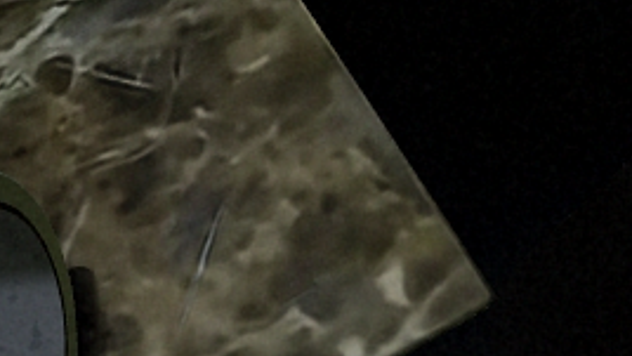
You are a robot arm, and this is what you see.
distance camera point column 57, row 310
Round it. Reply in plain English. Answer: Approximately 22 centimetres.
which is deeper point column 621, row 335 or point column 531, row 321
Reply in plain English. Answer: Point column 531, row 321 is the more distant one.
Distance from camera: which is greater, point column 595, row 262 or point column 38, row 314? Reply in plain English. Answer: Point column 595, row 262.
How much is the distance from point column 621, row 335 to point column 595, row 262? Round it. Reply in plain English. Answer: roughly 7 centimetres
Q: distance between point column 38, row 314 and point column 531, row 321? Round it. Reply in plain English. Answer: approx 66 centimetres
